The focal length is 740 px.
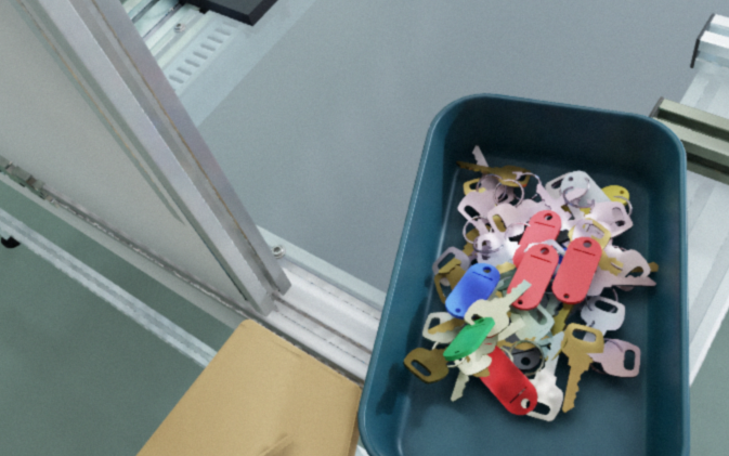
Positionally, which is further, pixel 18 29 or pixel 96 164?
pixel 96 164

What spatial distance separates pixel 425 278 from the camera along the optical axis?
488 millimetres

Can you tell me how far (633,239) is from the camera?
483 millimetres

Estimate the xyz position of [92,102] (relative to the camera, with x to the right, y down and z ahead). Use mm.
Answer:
(-127, -59, 348)

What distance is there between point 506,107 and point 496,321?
15.3 centimetres

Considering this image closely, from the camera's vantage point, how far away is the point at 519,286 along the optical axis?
0.458 m

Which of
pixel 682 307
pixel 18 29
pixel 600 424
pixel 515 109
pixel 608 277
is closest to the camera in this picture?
pixel 18 29

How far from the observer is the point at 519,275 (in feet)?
1.519

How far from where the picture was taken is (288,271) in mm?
531

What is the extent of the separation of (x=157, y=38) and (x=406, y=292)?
0.395m

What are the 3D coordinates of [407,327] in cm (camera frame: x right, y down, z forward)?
(2.7, 6.2, 46.0)

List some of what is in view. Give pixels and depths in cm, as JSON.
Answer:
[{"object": "red tag", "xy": [575, 283], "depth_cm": 45.3}]

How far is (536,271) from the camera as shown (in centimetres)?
46.2

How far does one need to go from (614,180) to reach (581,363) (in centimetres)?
14.4

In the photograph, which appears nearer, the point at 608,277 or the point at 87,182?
the point at 608,277

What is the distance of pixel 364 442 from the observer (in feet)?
1.288

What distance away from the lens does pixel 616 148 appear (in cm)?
49.5

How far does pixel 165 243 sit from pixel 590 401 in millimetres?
298
